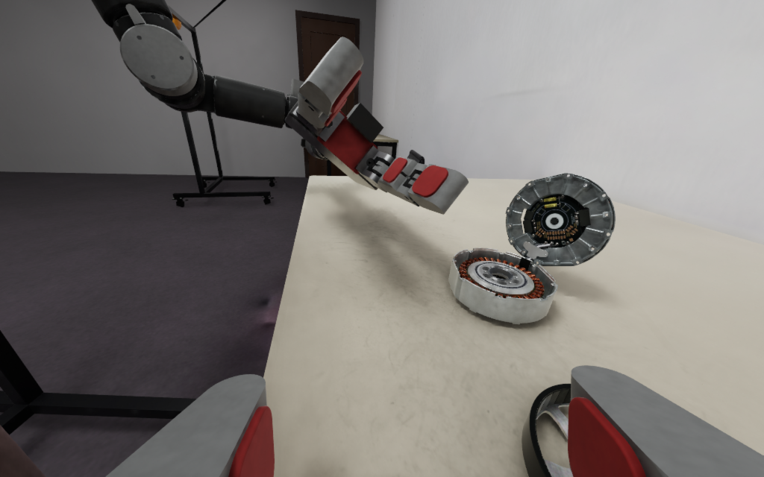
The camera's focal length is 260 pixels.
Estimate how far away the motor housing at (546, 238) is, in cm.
23.9
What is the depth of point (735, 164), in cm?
49.0
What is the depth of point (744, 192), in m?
0.48
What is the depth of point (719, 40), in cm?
50.5
